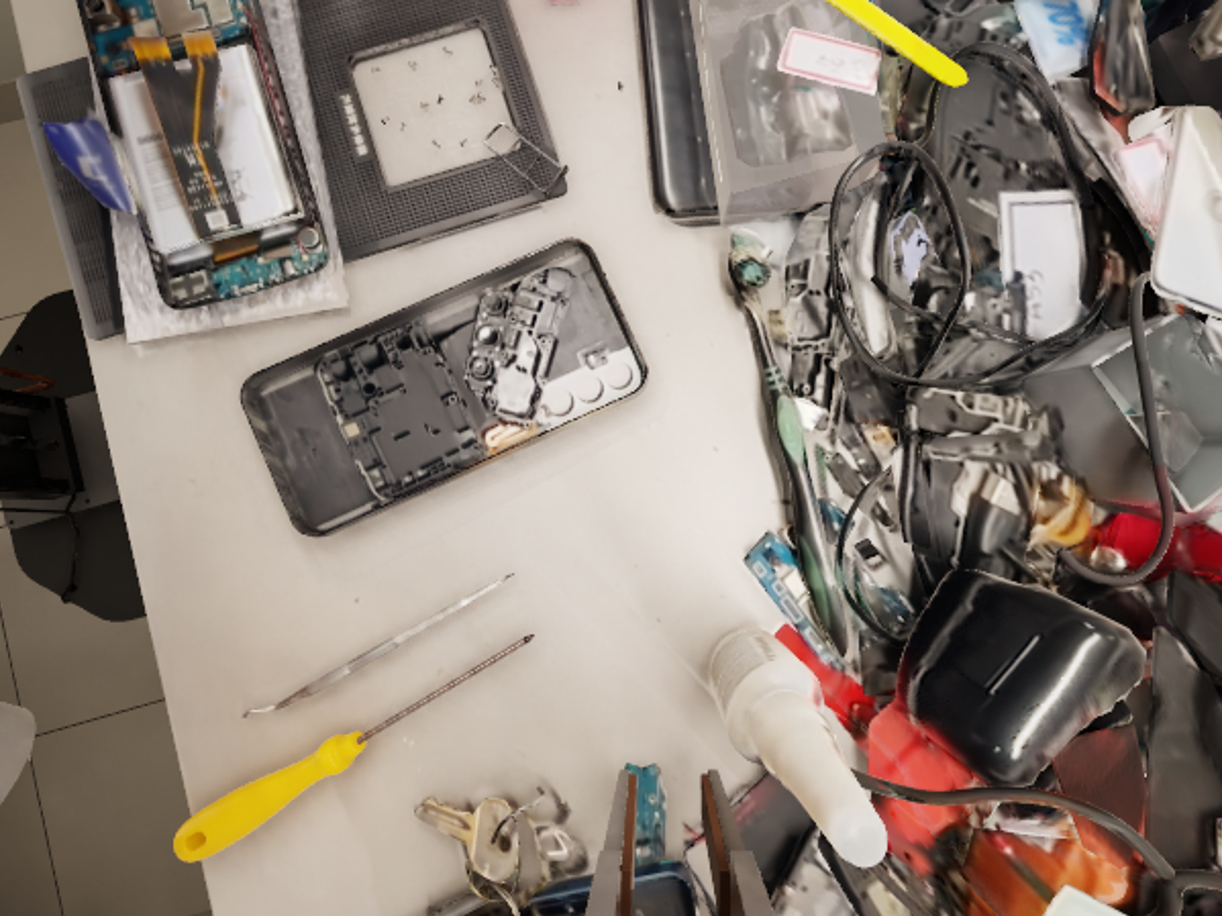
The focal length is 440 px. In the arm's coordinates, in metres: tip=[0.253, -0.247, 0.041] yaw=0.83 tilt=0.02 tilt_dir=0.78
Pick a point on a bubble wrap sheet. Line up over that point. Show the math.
Bubble wrap sheet: at (145, 304)
Spot straight below the gripper: (665, 753)
Error right in the picture ≈ -0.235 m
Error up in the picture ≈ 0.201 m
Picture right, in the arm's axes = (cos(yaw), sin(yaw)) = (cos(0.83), sin(0.83)) = (0.675, 0.738)
Picture up, in the arm's axes = (-sin(yaw), cos(yaw)) = (-0.738, 0.675)
Move = error right * picture right + error up * picture up = -0.235 * (0.675, 0.738) + 0.201 * (-0.738, 0.675) = (-0.307, -0.038) m
Target = tip + move = (0.253, -0.247) + (-0.307, -0.038) = (-0.054, -0.285) m
Length of the move = sqrt((-0.307)^2 + (-0.038)^2) = 0.309 m
Lined up to begin with (within 0.02 m)? 0.309 >= 0.02, so no
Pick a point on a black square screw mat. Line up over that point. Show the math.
Black square screw mat: at (492, 182)
Spot straight below the gripper: (665, 753)
Error right in the picture ≈ -0.081 m
Error up in the picture ≈ 0.262 m
Picture right, in the arm's axes = (cos(yaw), sin(yaw)) = (cos(0.83), sin(0.83)) = (0.675, 0.738)
Picture up, in the arm's axes = (-sin(yaw), cos(yaw)) = (-0.738, 0.675)
Move = error right * picture right + error up * picture up = -0.081 * (0.675, 0.738) + 0.262 * (-0.738, 0.675) = (-0.248, 0.117) m
Target = tip + move = (0.253, -0.247) + (-0.248, 0.117) = (0.005, -0.130) m
Length of the move = sqrt((-0.248)^2 + 0.117^2) = 0.274 m
Lined up to begin with (within 0.02 m)? 0.274 >= 0.02, so no
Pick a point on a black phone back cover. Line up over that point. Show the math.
Black phone back cover: at (592, 345)
Spot straight below the gripper: (665, 753)
Error right in the picture ≈ -0.034 m
Error up in the picture ≈ 0.185 m
Picture right, in the arm's axes = (cos(yaw), sin(yaw)) = (cos(0.83), sin(0.83)) = (0.675, 0.738)
Picture up, in the arm's axes = (-sin(yaw), cos(yaw)) = (-0.738, 0.675)
Move = error right * picture right + error up * picture up = -0.034 * (0.675, 0.738) + 0.185 * (-0.738, 0.675) = (-0.159, 0.100) m
Target = tip + move = (0.253, -0.247) + (-0.159, 0.100) = (0.094, -0.147) m
Length of the move = sqrt((-0.159)^2 + 0.100^2) = 0.188 m
Lined up to begin with (within 0.02 m)? 0.188 >= 0.02, so no
